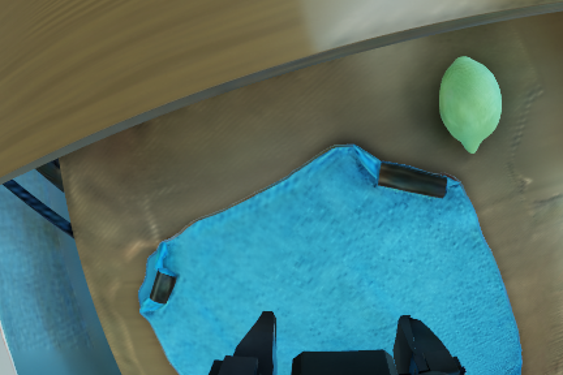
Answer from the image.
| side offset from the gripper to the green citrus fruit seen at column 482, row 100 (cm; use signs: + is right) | 9.4 |
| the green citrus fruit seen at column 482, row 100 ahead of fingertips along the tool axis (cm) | 6.5 |
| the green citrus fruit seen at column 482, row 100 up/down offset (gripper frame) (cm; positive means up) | 10.9 |
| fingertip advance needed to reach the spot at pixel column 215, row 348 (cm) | 9.8 |
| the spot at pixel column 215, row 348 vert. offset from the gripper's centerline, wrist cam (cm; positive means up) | -9.5 |
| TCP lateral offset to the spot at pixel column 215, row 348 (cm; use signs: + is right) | -9.6 |
